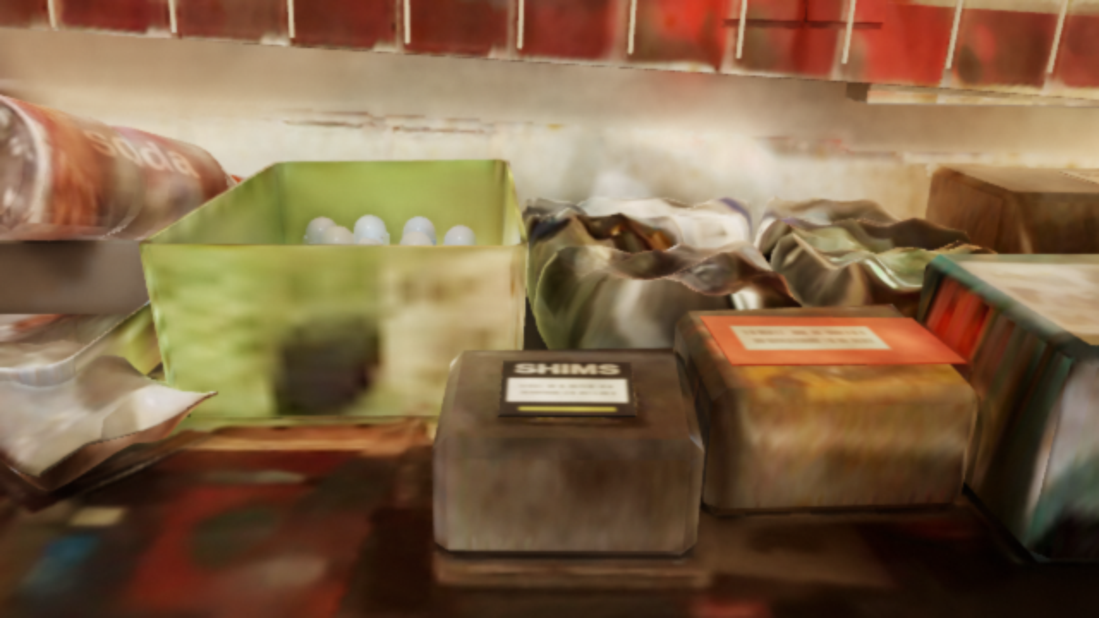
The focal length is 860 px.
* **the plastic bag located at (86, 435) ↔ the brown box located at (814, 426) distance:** 20.5 centimeters
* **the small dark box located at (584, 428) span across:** 6.9 centimeters
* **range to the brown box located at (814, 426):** 24.0 centimeters
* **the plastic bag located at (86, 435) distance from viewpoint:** 24.5 centimeters
